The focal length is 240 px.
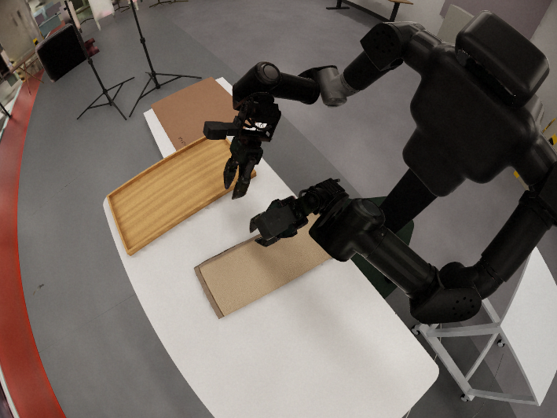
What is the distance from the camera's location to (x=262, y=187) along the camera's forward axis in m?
0.807

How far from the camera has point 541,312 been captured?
62.4 centimetres

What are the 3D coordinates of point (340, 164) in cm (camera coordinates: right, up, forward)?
(48.3, 34.7, 184.5)

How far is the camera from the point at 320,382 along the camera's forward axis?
0.539m

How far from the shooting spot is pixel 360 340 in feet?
1.948

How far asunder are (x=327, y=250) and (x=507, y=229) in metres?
0.373

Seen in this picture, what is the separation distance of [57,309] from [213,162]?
1.758 metres

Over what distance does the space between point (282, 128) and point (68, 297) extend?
2.203 meters

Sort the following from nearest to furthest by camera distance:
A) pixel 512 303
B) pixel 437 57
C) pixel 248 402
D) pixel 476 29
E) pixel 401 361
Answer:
pixel 476 29 → pixel 437 57 → pixel 248 402 → pixel 401 361 → pixel 512 303

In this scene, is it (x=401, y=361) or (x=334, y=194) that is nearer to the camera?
(x=334, y=194)

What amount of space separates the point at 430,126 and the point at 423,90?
80 mm

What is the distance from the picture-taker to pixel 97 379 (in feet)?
3.400

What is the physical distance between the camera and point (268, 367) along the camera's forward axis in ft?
1.825

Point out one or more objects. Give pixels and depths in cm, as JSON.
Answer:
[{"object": "wooden tray wall", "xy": [130, 182], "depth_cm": 77.7}, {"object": "white wheeled table", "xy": [538, 303], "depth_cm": 64.6}]

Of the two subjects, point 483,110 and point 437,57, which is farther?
point 437,57

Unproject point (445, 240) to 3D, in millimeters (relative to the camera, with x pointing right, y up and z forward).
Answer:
(1293, -245, 1585)

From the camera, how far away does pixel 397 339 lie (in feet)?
1.945

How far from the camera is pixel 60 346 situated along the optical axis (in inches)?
42.75
